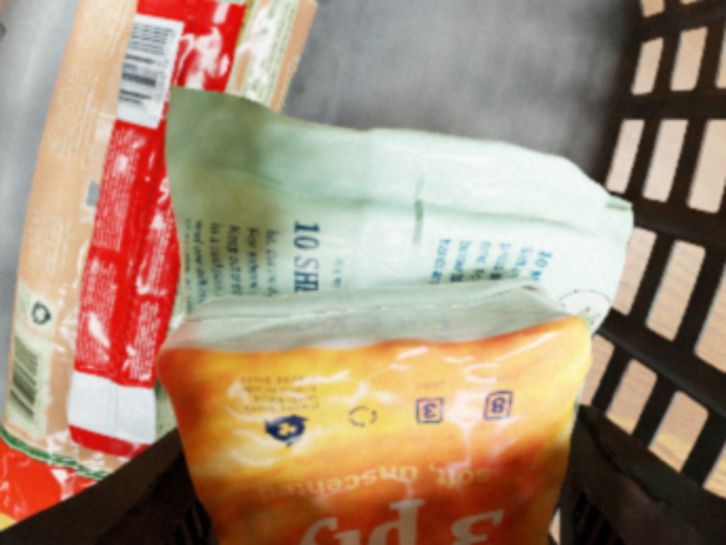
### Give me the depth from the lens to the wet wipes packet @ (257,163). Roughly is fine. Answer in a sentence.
The camera sees the wet wipes packet @ (257,163) at a depth of 0.08 m.

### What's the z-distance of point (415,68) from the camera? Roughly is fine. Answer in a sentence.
Relative to the camera, point (415,68) sits at a depth of 0.18 m.

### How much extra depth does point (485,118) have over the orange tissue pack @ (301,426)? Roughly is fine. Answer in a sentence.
Along the optical axis, point (485,118) is offset behind the orange tissue pack @ (301,426) by 0.13 m.

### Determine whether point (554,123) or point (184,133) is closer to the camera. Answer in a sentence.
Of the two, point (554,123) and point (184,133), the one nearest the camera is point (184,133).

